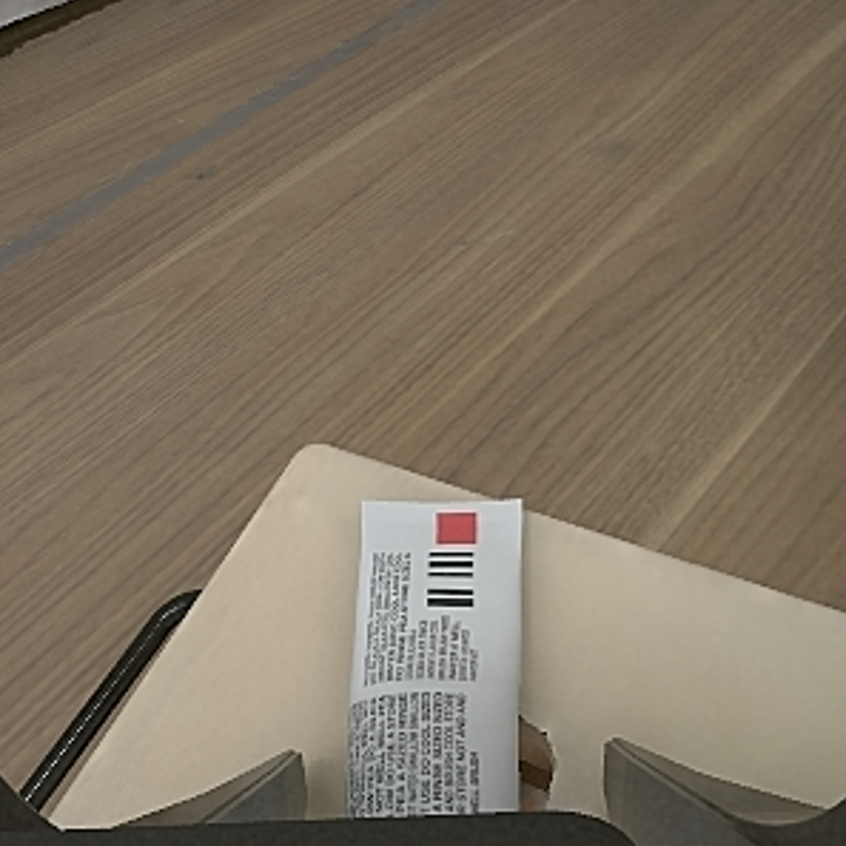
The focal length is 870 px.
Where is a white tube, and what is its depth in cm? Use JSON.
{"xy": [425, 699], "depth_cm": 15.0}
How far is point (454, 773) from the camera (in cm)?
14.0
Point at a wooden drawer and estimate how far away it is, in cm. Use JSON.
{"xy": [129, 662], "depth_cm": 24.7}
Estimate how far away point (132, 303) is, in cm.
42.6
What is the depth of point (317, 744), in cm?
16.3
